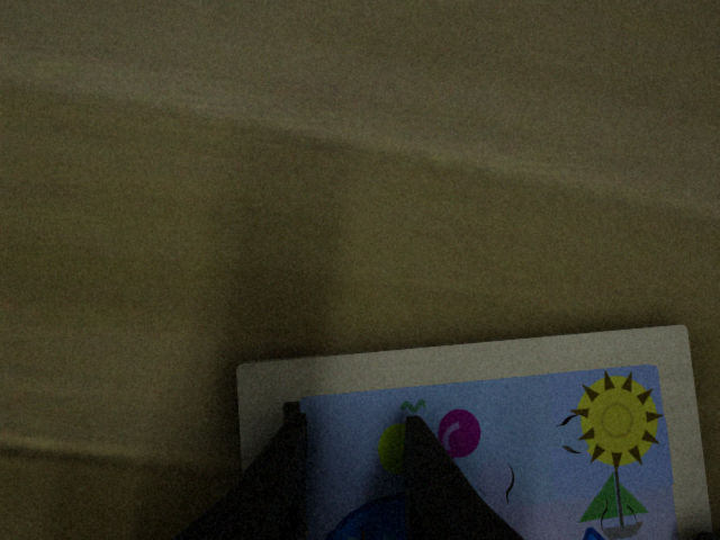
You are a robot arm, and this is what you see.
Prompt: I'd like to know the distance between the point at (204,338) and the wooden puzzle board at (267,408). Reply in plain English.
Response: Around 22 millimetres, point to point.

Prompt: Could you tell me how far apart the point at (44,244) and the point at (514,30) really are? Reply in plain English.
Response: Somewhere around 127 millimetres.

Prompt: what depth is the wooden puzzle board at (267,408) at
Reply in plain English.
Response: About 108 millimetres.

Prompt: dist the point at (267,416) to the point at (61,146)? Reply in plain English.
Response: The distance is about 77 millimetres.

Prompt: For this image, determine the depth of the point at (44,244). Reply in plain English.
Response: Its depth is about 111 millimetres.

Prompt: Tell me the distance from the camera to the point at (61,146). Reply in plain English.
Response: Depth: 113 millimetres.

